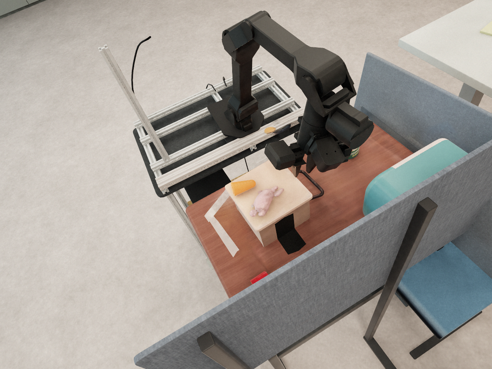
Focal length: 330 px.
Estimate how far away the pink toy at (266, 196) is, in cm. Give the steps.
Physical span ≈ 8.8 cm
Edges: (251, 216), (275, 185)
Apparent span = √((275 − 251)² + (216 − 185)²) = 39 px
Depth = focal length × physical span ÷ apparent span = 330 × 8.8 ÷ 39 = 74.5 cm
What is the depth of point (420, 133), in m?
0.899
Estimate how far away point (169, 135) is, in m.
1.148
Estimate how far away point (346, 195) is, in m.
0.848
